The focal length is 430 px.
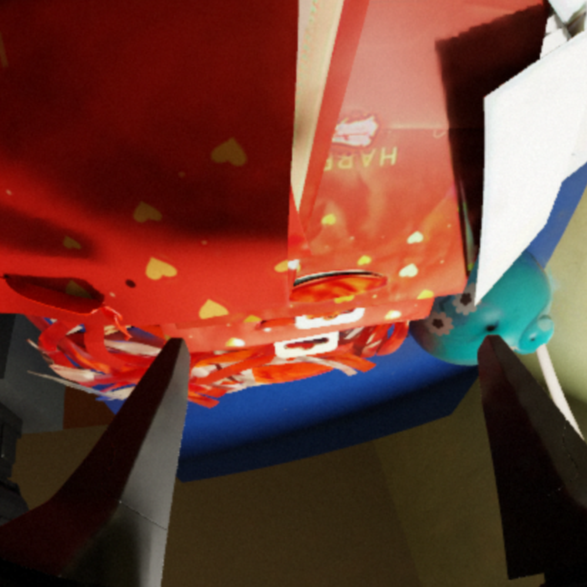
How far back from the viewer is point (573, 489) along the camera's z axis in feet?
0.25

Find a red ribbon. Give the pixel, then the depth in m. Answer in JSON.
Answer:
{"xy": [101, 355], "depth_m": 0.319}

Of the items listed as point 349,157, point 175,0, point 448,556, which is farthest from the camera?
point 448,556

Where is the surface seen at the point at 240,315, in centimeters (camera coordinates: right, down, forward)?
(-3.3, 1.4, 26.8)

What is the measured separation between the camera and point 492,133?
0.16 meters

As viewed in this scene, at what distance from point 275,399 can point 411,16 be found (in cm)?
44.6

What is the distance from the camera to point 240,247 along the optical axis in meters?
0.13

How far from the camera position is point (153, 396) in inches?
3.99

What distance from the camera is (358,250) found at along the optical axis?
245 millimetres

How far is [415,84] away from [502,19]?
54 millimetres

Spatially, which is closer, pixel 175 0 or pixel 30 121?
pixel 175 0

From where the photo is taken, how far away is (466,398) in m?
0.71

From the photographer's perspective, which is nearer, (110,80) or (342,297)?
(110,80)

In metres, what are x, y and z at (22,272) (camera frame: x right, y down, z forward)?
(-0.108, -0.006, 0.148)

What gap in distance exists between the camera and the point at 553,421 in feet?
0.30

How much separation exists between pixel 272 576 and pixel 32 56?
1468mm

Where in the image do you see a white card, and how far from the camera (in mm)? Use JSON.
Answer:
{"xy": [529, 126], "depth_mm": 170}

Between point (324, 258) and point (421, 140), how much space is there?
0.283ft

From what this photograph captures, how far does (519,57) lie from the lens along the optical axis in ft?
0.54
